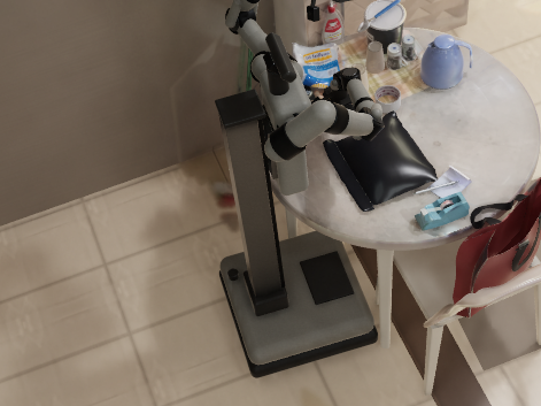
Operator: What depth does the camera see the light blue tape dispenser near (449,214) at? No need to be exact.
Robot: Roughly 3.5 m.
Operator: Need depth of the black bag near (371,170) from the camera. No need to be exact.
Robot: Roughly 3.6 m.
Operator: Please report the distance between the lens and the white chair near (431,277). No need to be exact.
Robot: Around 3.8 m.
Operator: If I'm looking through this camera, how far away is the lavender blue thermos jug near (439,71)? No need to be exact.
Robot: Roughly 3.8 m from the viewpoint.
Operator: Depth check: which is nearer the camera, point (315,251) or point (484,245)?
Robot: Point (484,245), I think.
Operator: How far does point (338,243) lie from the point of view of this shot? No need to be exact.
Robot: Approximately 4.2 m.
